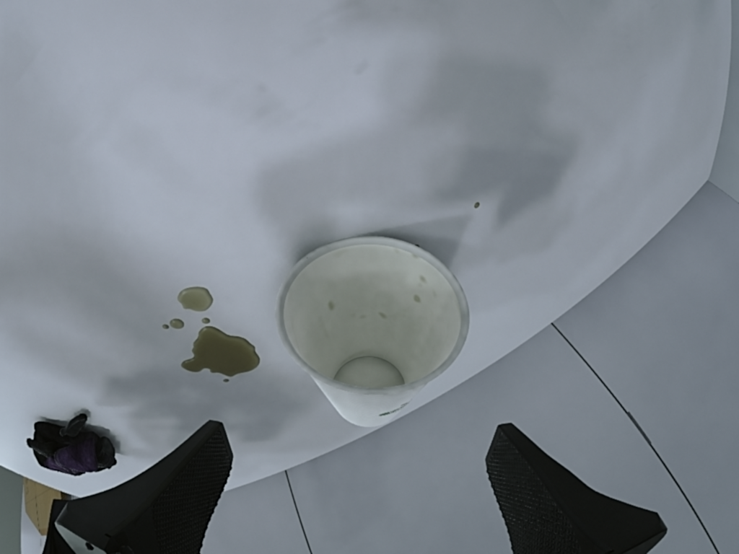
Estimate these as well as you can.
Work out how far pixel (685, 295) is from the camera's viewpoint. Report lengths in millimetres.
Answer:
278 mm from the camera.
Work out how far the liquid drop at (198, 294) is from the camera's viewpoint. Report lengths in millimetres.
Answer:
158 mm from the camera.
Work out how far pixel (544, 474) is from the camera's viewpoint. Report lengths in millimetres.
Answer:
71 mm from the camera.
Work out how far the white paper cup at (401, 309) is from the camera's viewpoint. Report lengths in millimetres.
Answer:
199 mm from the camera.
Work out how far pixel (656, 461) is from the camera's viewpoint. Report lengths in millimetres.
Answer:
201 mm from the camera.
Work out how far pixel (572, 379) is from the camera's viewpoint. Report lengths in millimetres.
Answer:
304 mm from the camera.
